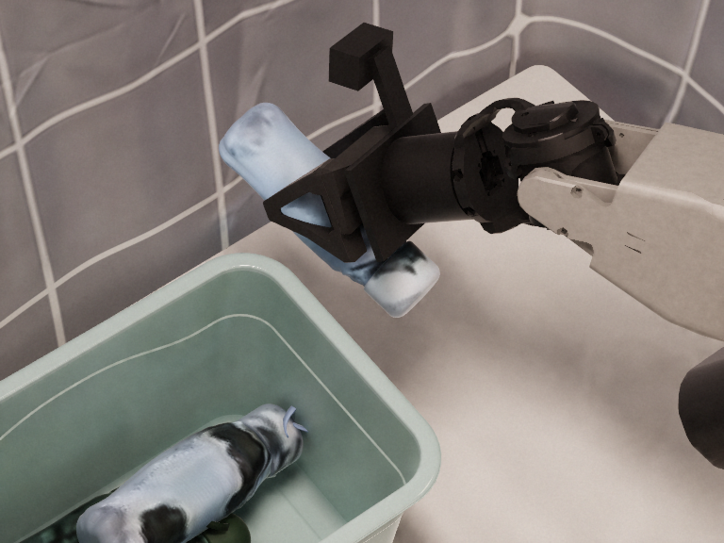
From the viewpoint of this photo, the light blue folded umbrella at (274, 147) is 1.34 m away.
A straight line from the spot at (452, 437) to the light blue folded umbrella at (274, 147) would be 0.27 m long.
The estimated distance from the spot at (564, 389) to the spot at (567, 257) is 0.12 m.
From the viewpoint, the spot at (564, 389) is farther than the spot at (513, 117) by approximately 0.27 m.
